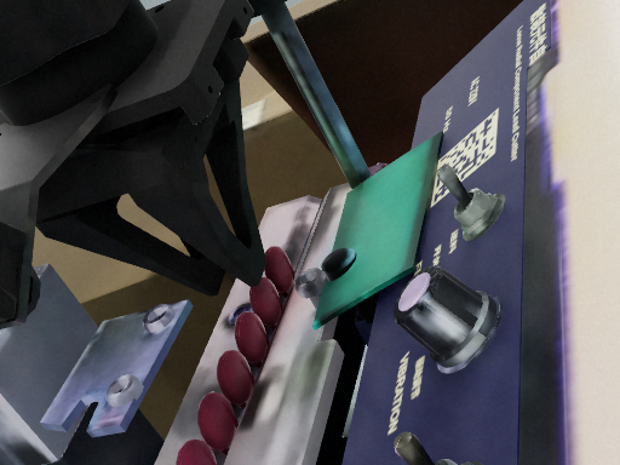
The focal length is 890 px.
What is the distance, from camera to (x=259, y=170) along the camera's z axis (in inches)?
40.66

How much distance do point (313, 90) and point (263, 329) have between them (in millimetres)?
101

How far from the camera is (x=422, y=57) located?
70.5cm

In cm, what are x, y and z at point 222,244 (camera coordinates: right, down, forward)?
(-3.0, 0.4, 30.8)

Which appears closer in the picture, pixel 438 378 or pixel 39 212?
pixel 438 378

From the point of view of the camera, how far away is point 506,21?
0.398m

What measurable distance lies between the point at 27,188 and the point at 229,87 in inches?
3.66

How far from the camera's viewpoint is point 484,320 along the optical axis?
0.232 metres

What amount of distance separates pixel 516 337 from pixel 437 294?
0.022 m

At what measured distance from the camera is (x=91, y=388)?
0.893ft

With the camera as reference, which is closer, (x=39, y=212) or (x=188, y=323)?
(x=39, y=212)

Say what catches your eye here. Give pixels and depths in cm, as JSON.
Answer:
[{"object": "control knob", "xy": [442, 300], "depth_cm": 23.0}]

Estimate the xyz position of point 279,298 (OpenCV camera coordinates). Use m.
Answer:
(-0.012, 0.027, 0.359)

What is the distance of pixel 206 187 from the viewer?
0.946 feet

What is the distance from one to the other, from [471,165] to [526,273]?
9.0 centimetres

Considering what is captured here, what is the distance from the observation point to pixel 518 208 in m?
0.267

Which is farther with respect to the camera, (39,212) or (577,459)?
(39,212)

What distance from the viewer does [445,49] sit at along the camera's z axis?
69.8 centimetres
